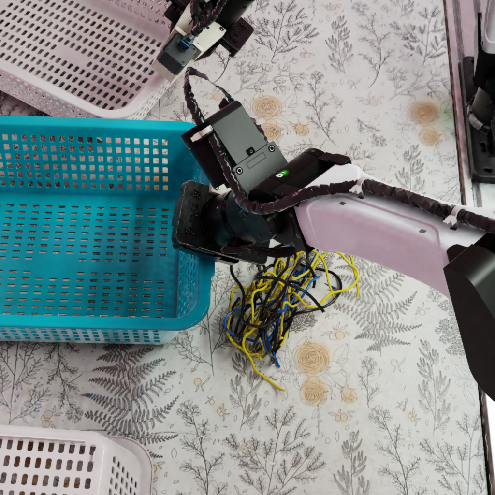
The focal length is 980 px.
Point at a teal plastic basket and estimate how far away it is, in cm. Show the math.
Pixel: (11, 125)
Endpoints: (107, 118), (107, 343)
Span in the image = 343 − 118 = 225 px
Physical span ≈ 25.0 cm
Depth = focal length × physical span ÷ span in the image = 980 × 25.0 ÷ 225 = 108.9 cm
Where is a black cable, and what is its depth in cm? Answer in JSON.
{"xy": [265, 314], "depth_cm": 102.2}
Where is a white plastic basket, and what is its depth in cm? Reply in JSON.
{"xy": [10, 70], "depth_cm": 113.8}
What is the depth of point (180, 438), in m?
1.019
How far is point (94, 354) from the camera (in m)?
1.066
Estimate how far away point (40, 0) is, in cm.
135.2
